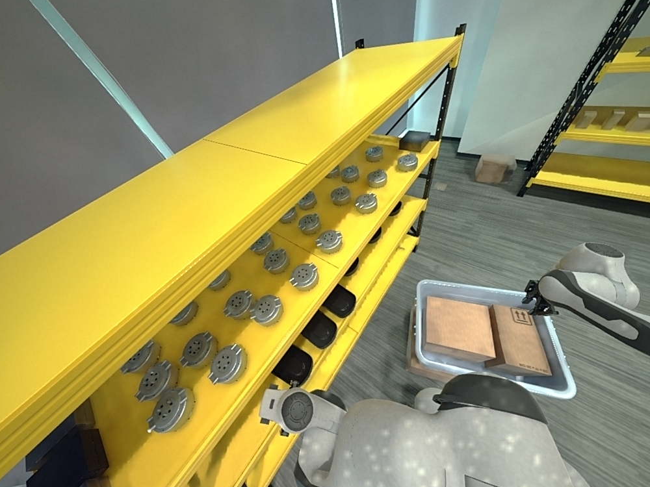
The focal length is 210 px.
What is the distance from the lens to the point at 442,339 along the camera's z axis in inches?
42.20

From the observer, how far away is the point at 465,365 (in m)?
1.157

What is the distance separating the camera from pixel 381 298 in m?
1.501

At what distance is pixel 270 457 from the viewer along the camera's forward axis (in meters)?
1.095

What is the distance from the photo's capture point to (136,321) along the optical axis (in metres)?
0.285

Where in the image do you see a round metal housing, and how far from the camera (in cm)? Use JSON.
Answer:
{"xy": [270, 310], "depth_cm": 65.7}

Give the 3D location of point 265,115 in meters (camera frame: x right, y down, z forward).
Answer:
(-0.198, -0.424, 0.684)

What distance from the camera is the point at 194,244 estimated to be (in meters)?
0.345

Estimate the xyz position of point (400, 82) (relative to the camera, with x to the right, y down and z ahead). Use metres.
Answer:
(0.223, -0.480, 0.610)

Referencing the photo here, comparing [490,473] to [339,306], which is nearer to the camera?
[490,473]

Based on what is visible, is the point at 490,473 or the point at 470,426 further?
the point at 470,426

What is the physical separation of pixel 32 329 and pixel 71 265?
4.78 inches

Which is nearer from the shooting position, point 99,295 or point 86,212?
point 99,295

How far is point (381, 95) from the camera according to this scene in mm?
576

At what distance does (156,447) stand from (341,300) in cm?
79.2

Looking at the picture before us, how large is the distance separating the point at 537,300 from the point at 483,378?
71.8 cm

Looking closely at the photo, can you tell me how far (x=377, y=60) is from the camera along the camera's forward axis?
0.818m

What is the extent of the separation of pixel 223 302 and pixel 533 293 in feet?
3.714

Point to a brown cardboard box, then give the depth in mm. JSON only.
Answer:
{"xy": [448, 321], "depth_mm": 1119}
